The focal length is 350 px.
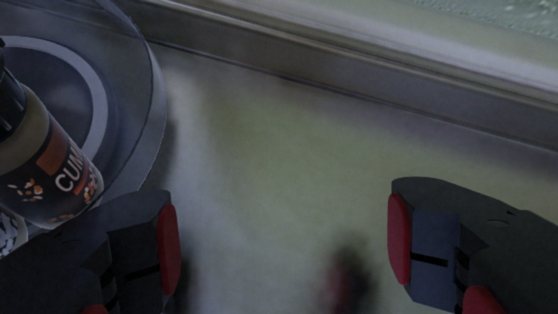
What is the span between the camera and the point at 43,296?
0.260 feet

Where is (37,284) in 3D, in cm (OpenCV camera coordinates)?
(-5.9, 3.1, 8.4)

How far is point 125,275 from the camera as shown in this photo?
0.416ft

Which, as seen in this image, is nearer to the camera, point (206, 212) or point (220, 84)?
point (206, 212)

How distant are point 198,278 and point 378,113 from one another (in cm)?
16.6

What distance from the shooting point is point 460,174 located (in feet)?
0.779

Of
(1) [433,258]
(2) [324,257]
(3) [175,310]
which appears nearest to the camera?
(1) [433,258]

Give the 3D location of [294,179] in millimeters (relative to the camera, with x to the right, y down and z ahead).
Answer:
(10, 14, 222)

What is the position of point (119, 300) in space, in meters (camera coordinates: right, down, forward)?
(-0.057, 0.052, 0.125)

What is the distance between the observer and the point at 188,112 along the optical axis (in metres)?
0.237

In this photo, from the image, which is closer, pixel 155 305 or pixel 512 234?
pixel 512 234

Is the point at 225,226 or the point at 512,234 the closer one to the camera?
the point at 512,234

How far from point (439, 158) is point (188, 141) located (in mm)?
172

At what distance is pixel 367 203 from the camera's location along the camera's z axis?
220 mm

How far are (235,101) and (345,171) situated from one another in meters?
0.091

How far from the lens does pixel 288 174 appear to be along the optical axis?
0.734ft

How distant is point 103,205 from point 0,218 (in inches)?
1.82

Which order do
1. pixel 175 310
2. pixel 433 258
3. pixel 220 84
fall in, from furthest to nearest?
pixel 220 84 → pixel 175 310 → pixel 433 258

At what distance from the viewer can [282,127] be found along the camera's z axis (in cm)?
24.0

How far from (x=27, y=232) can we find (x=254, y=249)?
115 mm

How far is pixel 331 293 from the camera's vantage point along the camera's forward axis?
19.3cm

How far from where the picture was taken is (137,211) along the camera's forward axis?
0.139 m
